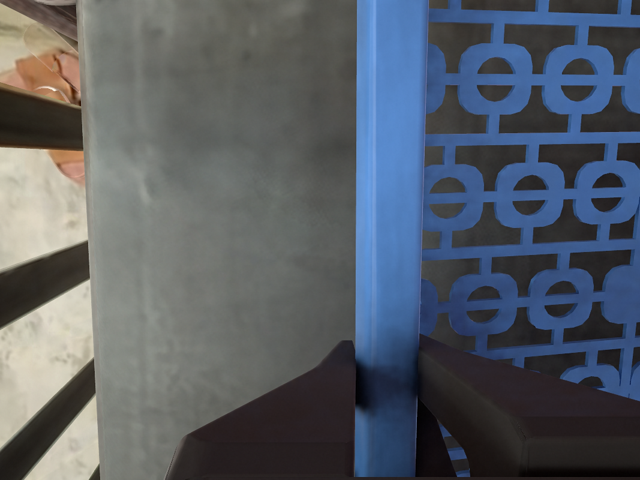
distance camera to the spot at pixel (486, 251) = 16.7 cm.
the blue plastic tray seen at (386, 427) observed depth = 10.6 cm.
distant one of the spot at pixel (368, 8), the spot at pixel (489, 465) = The spot at pixel (368, 8).
z offset the spot at pixel (83, 225) from the spot at pixel (632, 208) = 85.3 cm.
which farther the spot at pixel (79, 447) vs the spot at pixel (514, 359) = The spot at pixel (79, 447).
Distance (the spot at pixel (486, 251), the spot at pixel (632, 208)) = 4.8 cm.
the spot at pixel (514, 359) / the blue plastic tray seen at (386, 427) distance = 8.5 cm.
